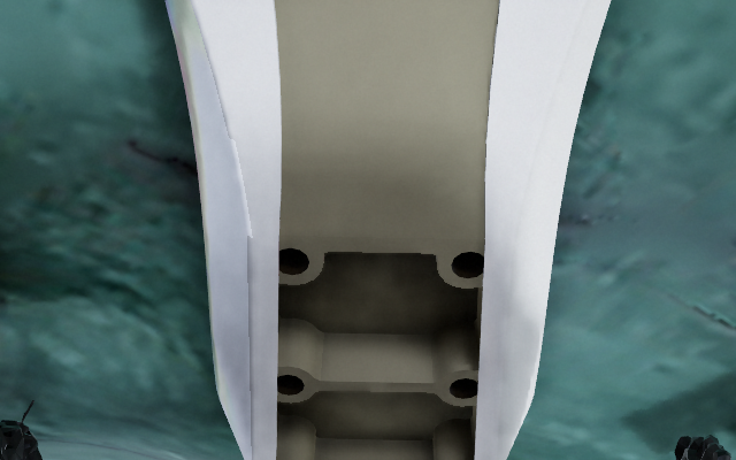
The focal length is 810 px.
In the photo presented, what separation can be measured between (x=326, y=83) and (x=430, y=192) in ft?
0.051

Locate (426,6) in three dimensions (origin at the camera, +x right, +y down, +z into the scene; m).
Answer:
(0.005, -0.020, 0.071)

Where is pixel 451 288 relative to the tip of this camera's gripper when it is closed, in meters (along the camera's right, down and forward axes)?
(0.012, -0.022, 0.002)

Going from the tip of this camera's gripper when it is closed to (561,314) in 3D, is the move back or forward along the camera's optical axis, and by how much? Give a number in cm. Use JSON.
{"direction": "forward", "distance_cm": 2.1}

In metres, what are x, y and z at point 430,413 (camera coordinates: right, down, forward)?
(0.009, 0.026, 0.116)

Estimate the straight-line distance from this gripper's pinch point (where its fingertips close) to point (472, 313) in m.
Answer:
0.025

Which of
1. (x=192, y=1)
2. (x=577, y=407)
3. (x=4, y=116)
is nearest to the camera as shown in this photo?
(x=192, y=1)

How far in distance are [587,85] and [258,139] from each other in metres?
0.040

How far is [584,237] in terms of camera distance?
111 mm

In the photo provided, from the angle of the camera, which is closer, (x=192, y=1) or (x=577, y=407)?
(x=192, y=1)

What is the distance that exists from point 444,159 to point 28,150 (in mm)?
51

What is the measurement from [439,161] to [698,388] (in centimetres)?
8.1

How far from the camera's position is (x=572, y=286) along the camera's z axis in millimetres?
116

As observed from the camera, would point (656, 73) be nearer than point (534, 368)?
Yes

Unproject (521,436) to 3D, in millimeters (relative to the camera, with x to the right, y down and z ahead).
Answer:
(28, 37, 146)

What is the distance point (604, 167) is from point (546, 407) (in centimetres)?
5.1

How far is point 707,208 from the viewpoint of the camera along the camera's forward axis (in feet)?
0.355

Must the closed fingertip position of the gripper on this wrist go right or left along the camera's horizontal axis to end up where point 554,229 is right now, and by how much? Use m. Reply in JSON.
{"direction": "right", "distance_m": 0.025}

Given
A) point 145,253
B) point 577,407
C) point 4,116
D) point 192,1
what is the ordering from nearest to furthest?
point 192,1 → point 4,116 → point 145,253 → point 577,407

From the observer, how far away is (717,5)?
0.086m

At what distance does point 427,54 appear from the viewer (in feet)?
0.241

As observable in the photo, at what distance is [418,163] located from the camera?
0.080 meters

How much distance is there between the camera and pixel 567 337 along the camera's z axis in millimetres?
123

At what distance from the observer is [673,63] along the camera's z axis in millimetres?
92

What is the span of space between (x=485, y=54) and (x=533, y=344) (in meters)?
0.049

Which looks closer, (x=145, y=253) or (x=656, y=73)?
(x=656, y=73)

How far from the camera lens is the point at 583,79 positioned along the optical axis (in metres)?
0.084
